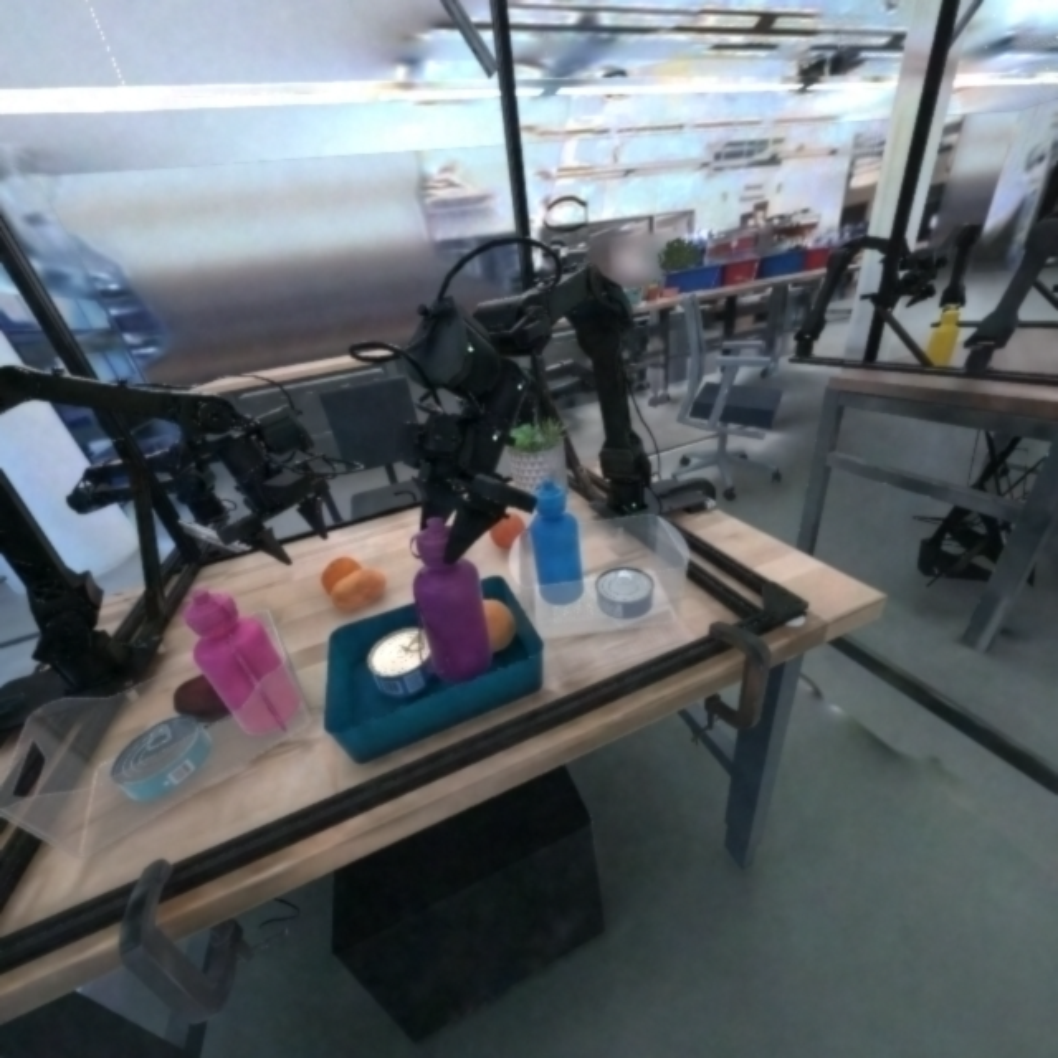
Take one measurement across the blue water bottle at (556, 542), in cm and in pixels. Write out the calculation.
Physical size: about 7.0 cm
Edge pixels: (532, 547), (580, 539)
Size in the image = sqrt((580 - 532)^2 + (547 - 539)^2) = 49 px
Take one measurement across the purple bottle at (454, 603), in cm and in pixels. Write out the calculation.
Physical size: about 7.1 cm
Edge pixels: (416, 610), (482, 599)
Size in the image = sqrt((482 - 416)^2 + (610 - 599)^2) = 67 px
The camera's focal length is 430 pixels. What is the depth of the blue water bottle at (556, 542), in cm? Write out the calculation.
Depth = focal length * physical size / size in the image = 430 * 7.0 / 49 = 61.4 cm
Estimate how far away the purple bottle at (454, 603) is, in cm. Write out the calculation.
Depth = focal length * physical size / size in the image = 430 * 7.1 / 67 = 45.6 cm
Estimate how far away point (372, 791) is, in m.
0.433
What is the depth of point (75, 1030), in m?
0.523
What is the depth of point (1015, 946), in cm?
85.8
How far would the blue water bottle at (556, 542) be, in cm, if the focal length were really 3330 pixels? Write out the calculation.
Depth = focal length * physical size / size in the image = 3330 * 7.0 / 49 = 475.7 cm
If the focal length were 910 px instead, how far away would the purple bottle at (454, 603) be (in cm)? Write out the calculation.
Depth = focal length * physical size / size in the image = 910 * 7.1 / 67 = 96.4 cm
